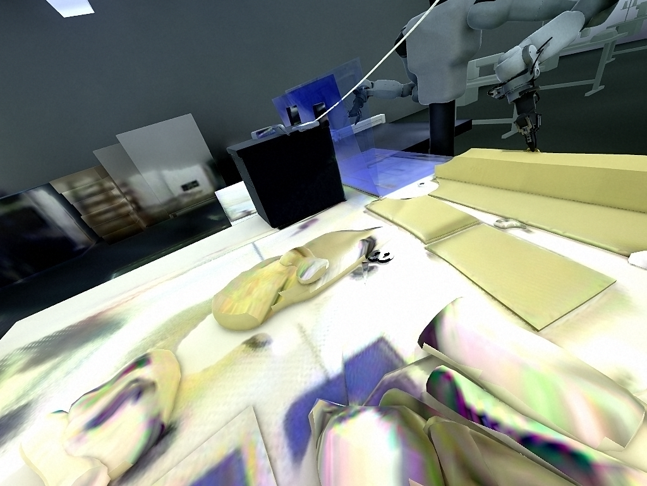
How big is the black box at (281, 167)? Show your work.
Real size ≈ 43.1 cm
Endpoints: (244, 182), (333, 147)
Size in the image = √((333 − 244)² + (182 − 147)²) = 96 px
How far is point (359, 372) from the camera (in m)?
0.449
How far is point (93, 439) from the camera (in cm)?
42.6
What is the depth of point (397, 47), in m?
1.314
